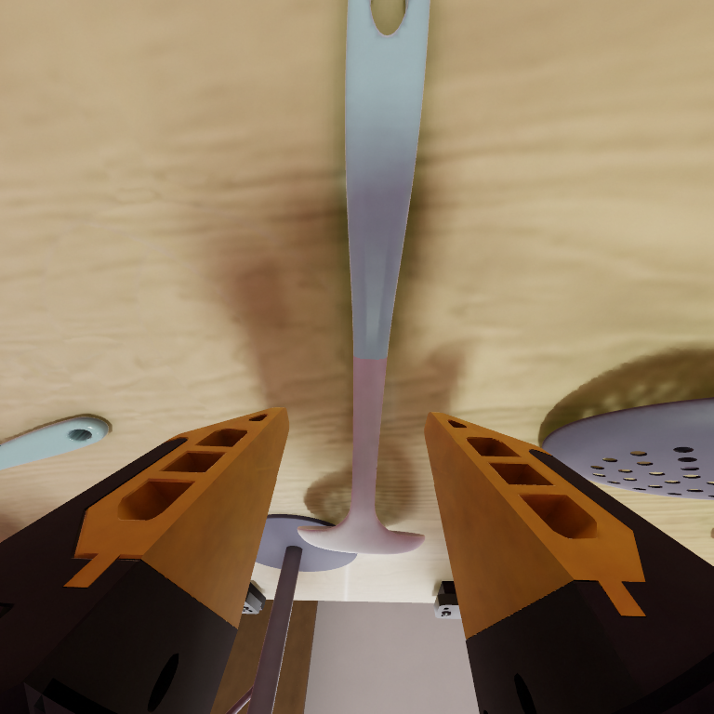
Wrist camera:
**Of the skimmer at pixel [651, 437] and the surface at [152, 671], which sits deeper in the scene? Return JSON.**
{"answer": "skimmer at pixel [651, 437]"}

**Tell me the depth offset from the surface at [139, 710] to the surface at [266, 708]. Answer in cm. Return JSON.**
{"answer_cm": 12.6}

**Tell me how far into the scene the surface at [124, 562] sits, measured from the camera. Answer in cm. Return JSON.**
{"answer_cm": 3.3}

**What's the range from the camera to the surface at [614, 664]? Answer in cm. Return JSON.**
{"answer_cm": 2.7}

